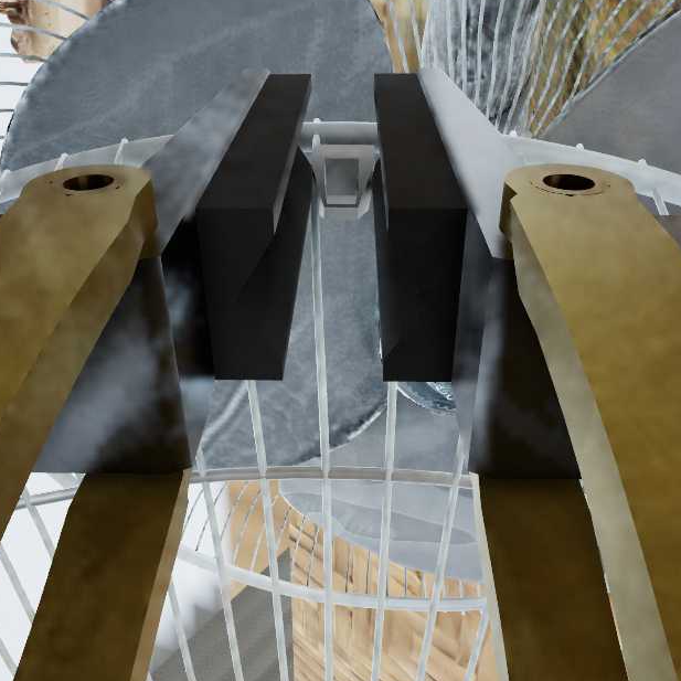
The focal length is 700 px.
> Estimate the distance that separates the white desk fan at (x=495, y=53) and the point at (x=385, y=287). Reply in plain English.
10 in or so.
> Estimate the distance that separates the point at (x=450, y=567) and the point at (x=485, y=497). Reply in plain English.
17 in or so.
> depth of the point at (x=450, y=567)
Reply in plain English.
Roughly 18 in.
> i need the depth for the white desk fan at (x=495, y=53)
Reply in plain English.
12 in.
